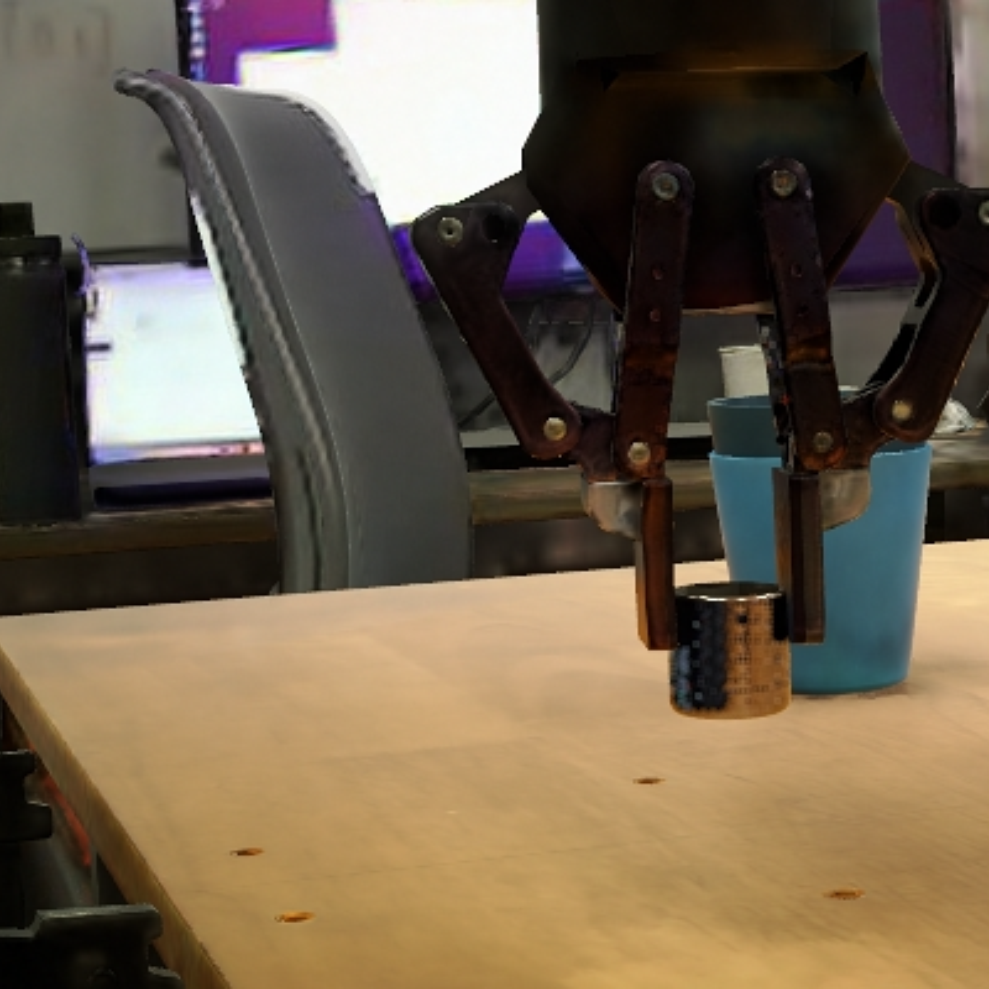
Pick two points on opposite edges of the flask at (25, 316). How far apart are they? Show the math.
Physical size ~ 26.8 cm
Edges: (19, 202), (37, 526)
Apparent size = sqrt((37 - 19)**2 + (526 - 202)**2) = 324 px
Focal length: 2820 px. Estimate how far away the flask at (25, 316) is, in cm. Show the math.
Distance = focal length * physical size / apparent size = 2820 * 26.8 / 324 = 233.3 cm
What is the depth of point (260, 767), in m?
0.877
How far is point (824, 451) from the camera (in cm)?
61.8
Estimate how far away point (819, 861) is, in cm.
71.6
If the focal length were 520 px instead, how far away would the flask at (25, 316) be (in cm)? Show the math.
Distance = focal length * physical size / apparent size = 520 * 26.8 / 324 = 43.0 cm
